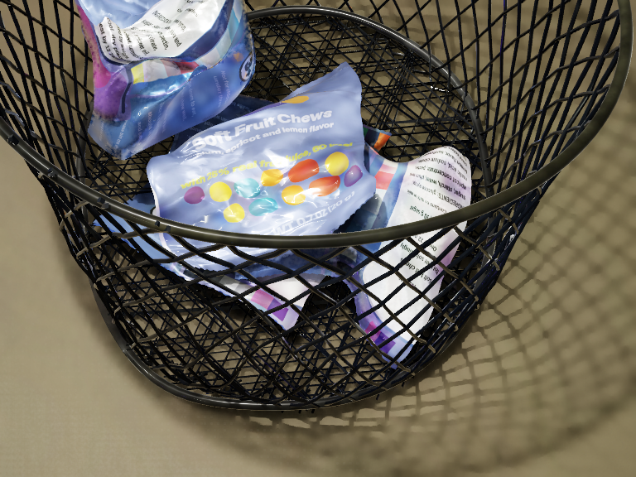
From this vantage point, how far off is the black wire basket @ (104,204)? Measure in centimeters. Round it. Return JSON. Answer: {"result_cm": 48}
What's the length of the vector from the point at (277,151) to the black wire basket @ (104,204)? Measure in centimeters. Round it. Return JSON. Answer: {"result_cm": 12}
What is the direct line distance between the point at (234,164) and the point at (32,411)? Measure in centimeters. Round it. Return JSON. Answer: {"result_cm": 9}
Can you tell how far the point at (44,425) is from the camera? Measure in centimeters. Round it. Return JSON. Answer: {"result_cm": 58}
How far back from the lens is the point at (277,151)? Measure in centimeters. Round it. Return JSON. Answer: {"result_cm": 59}
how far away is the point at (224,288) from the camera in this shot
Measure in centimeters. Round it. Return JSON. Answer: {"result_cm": 51}
